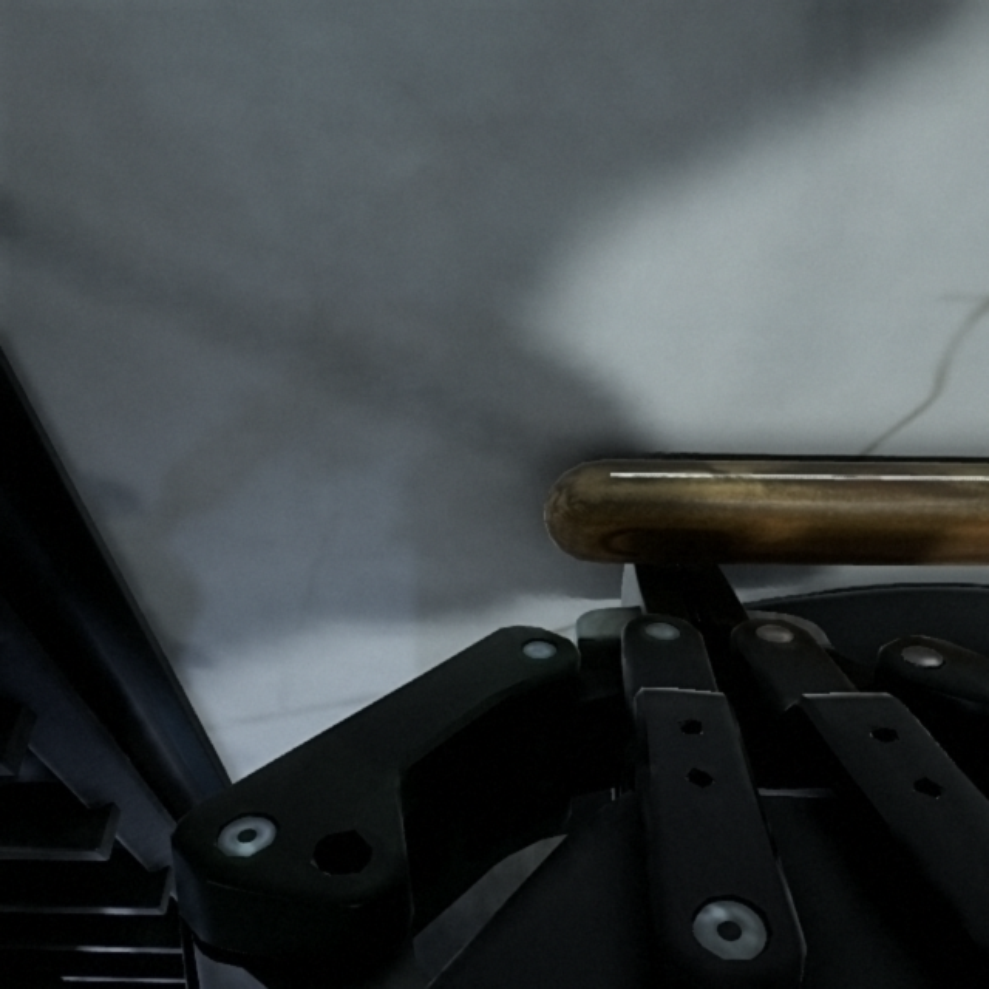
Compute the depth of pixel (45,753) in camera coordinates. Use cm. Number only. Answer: 19.2
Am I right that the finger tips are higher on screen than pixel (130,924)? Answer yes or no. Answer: yes
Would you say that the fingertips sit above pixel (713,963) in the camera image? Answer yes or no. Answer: yes
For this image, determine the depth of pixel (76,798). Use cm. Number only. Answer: 22.3
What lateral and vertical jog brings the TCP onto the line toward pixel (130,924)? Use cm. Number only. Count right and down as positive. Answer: -16.3, +17.5
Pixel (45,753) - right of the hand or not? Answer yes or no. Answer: no
